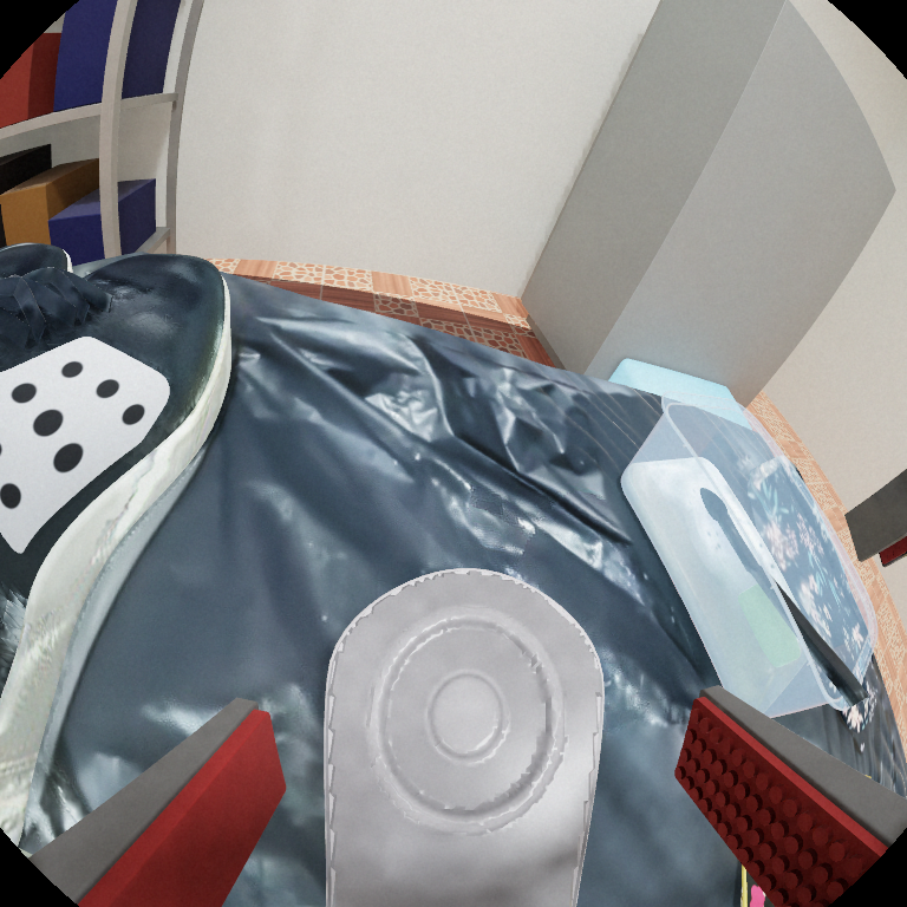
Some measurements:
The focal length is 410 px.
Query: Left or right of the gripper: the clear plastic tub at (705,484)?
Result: Right
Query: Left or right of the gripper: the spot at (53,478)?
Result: Left
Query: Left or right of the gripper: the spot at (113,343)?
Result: Left
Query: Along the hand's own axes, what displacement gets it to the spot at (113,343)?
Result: 12.6 cm left, 10.0 cm up and 2.8 cm forward
